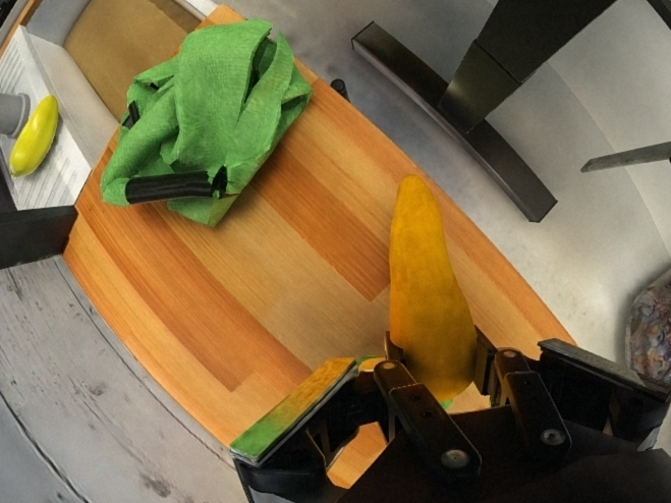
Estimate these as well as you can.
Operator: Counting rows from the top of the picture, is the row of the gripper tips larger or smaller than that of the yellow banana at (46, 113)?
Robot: The row number is larger for the gripper tips.
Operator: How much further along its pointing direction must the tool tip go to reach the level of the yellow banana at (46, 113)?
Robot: About 25 mm along the axis.
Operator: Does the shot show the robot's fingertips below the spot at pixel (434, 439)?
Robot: No.
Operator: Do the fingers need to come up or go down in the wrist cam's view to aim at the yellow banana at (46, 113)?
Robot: Move the hand up.
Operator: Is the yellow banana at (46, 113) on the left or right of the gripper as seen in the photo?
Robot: Left for the yellow banana at (46, 113).
